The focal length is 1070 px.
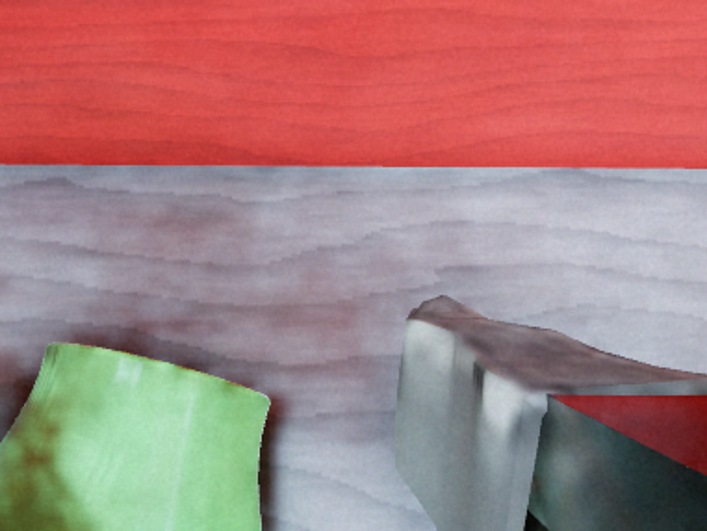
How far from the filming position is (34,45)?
0.109 meters

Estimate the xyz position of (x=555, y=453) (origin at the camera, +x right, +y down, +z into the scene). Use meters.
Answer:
(0.012, 0.012, 0.069)

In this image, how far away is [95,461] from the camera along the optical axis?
10.0 cm

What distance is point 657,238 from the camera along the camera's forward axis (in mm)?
134

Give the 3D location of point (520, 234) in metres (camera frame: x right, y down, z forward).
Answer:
(0.019, -0.004, 0.132)

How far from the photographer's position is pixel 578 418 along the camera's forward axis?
66mm

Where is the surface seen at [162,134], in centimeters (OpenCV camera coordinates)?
(-2.3, -1.6, 12.4)

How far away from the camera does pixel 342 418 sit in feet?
0.383

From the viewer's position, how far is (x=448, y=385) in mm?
89

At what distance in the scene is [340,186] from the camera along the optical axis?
13.2cm

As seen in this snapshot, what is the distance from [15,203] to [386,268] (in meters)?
0.045

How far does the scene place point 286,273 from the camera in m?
0.125

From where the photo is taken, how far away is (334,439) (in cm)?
11.5
